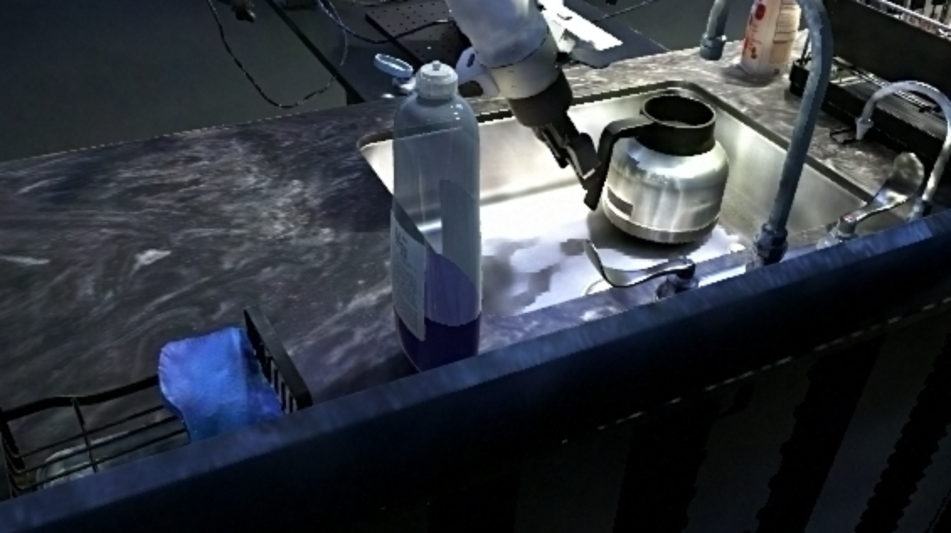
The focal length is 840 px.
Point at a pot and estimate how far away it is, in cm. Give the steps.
Pixel: (655, 162)
Edge pixels: (642, 238), (681, 96)
Size in pixels = sqrt((681 - 642)^2 + (238 - 96)^2) = 147 px
Actual size: about 20.4 cm
Depth = focal length * actual size / size in pixels = 840 * 20.4 / 147 = 116.6 cm
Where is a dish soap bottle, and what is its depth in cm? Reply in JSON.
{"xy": [448, 160], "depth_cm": 58.6}
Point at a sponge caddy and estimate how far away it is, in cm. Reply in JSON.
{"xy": [0, 471], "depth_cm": 50.0}
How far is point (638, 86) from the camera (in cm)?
122.1
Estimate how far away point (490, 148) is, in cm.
115.4
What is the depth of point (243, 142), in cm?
102.2
